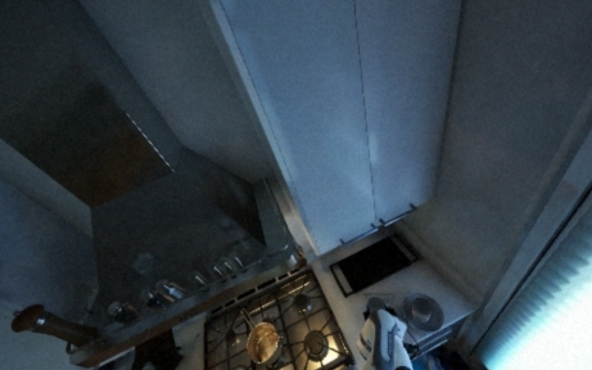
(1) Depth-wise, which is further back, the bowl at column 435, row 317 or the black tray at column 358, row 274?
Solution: The black tray is further.
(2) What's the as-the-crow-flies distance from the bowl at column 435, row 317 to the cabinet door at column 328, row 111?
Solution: My estimate is 1189 millimetres.
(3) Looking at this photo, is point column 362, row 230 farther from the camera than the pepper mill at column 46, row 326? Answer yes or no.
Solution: yes
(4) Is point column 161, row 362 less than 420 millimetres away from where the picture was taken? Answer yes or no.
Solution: no
